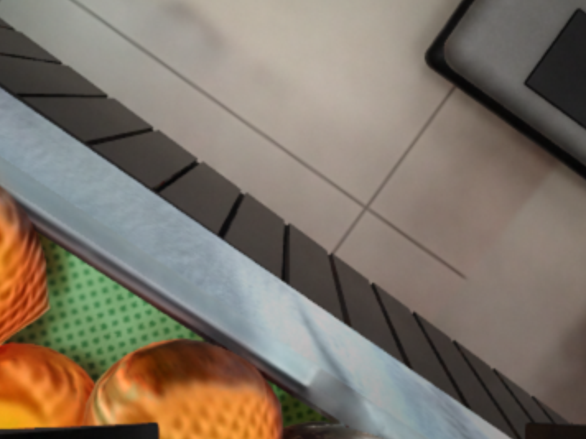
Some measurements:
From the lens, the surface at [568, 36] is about 38.0 inches away.
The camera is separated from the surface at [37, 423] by 11.1 inches.
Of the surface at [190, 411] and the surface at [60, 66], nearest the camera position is the surface at [190, 411].
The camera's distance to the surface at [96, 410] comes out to 11.1 inches.
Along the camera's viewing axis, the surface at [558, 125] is 39.6 inches out.
